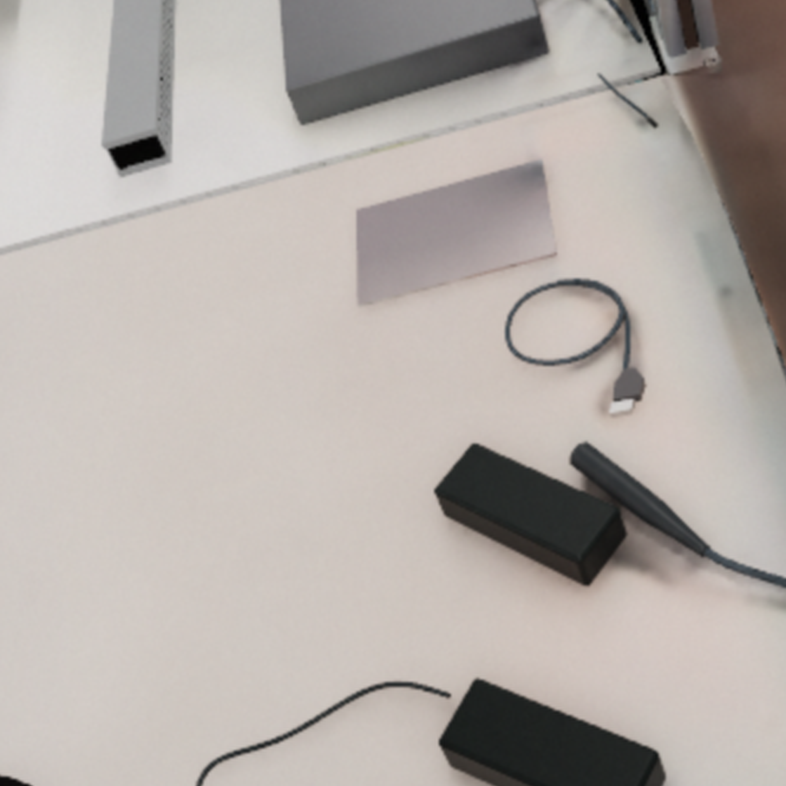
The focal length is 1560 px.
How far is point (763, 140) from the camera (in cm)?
113.1
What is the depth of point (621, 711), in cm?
85.2
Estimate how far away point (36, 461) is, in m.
1.134
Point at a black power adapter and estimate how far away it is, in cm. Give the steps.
Location: (468, 492)
Endpoints: (448, 470), (613, 552)
Size in the image = √((613 − 448)² + (552 − 470)²) = 184 px
Real size ≈ 11.5 cm
Depth = focal length × real size ÷ size in the image = 1560 × 11.5 ÷ 184 = 97.5 cm
